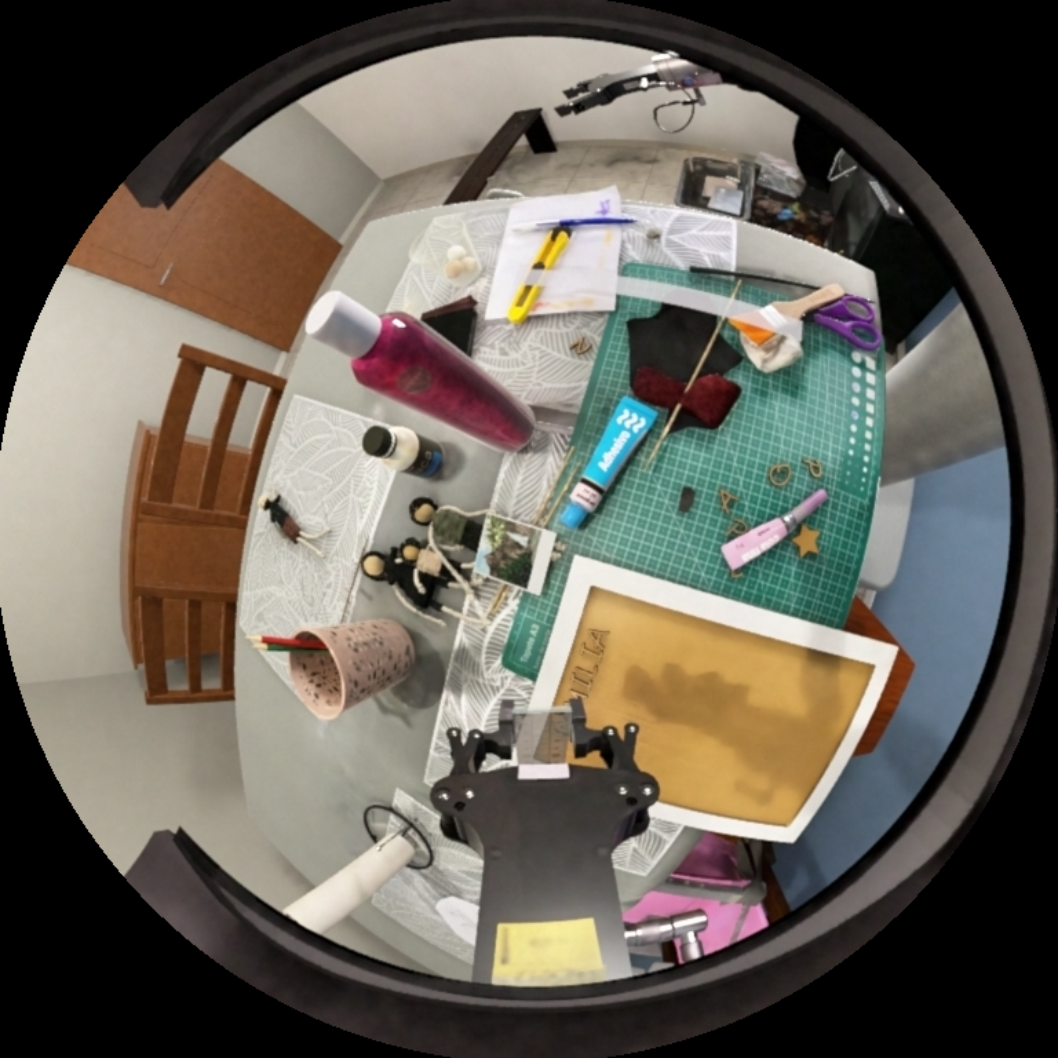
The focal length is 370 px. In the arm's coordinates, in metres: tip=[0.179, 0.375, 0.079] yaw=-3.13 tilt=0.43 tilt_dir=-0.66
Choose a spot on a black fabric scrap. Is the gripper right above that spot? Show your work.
Black fabric scrap: at (671, 342)
Going straight down, the gripper lands at: (591, 648)
Gap right in the picture ≈ 0.090 m
Gap up in the picture ≈ 0.283 m
Picture right, in the arm's axes = (cos(yaw), sin(yaw)) = (cos(-3.13), sin(-3.13)) = (-1.000, -0.012)
Picture up, in the arm's axes = (-sin(yaw), cos(yaw)) = (0.012, -1.000)
Move = gap right × picture right + gap up × picture up = 0.090 × (-1.000, -0.012) + 0.283 × (0.012, -1.000) = (-0.087, -0.284) m
Goal = tip + move = (0.179, 0.375) + (-0.087, -0.284) = (0.092, 0.091) m
Length of the move = √((-0.087)² + (-0.284)²) = 0.297 m
Lined up (within 0.02 m)? 0.297 ≥ 0.02, so no
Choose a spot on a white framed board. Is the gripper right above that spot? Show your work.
White framed board: at (710, 695)
Going straight down, the gripper lands at: (591, 648)
Gap right in the picture ≈ 0.110 m
Gap up in the picture ≈ -0.044 m
Picture right, in the arm's axes = (cos(yaw), sin(yaw)) = (cos(-3.13), sin(-3.13)) = (-1.000, -0.012)
Picture up, in the arm's axes = (-sin(yaw), cos(yaw)) = (0.012, -1.000)
Move = gap right × picture right + gap up × picture up = 0.110 × (-1.000, -0.012) + (-0.044) × (0.012, -1.000) = (-0.111, 0.043) m
Goal = tip + move = (0.179, 0.375) + (-0.111, 0.043) = (0.068, 0.418) m
Length of the move = √((-0.111)² + 0.043²) = 0.119 m
Lined up (within 0.02 m)? 0.119 ≥ 0.02, so no
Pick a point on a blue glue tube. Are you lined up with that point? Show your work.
Blue glue tube: at (627, 433)
Going straight down, the gripper lands at: (591, 648)
Gap right in the picture ≈ 0.038 m
Gap up in the picture ≈ 0.191 m
Picture right, in the arm's axes = (cos(yaw), sin(yaw)) = (cos(-3.13), sin(-3.13)) = (-1.000, -0.012)
Picture up, in the arm's axes = (-sin(yaw), cos(yaw)) = (0.012, -1.000)
Move = gap right × picture right + gap up × picture up = 0.038 × (-1.000, -0.012) + 0.191 × (0.012, -1.000) = (-0.036, -0.191) m
Goal = tip + move = (0.179, 0.375) + (-0.036, -0.191) = (0.143, 0.184) m
Length of the move = √((-0.036)² + (-0.191)²) = 0.194 m
Lined up (within 0.02 m)? 0.194 ≥ 0.02, so no
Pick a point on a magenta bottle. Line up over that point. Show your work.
Magenta bottle: at (469, 390)
Going straight down, the gripper lands at: (591, 648)
Gap right in the picture ≈ -0.059 m
Gap up in the picture ≈ 0.201 m
Picture right, in the arm's axes = (cos(yaw), sin(yaw)) = (cos(-3.13), sin(-3.13)) = (-1.000, -0.012)
Picture up, in the arm's axes = (-sin(yaw), cos(yaw)) = (0.012, -1.000)
Move = gap right × picture right + gap up × picture up = -0.059 × (-1.000, -0.012) + 0.201 × (0.012, -1.000) = (0.061, -0.200) m
Goal = tip + move = (0.179, 0.375) + (0.061, -0.200) = (0.240, 0.175) m
Length of the move = √(0.061² + (-0.200)²) = 0.209 m
Lined up before moving (within 0.02 m)? 0.209 ≥ 0.02, so no
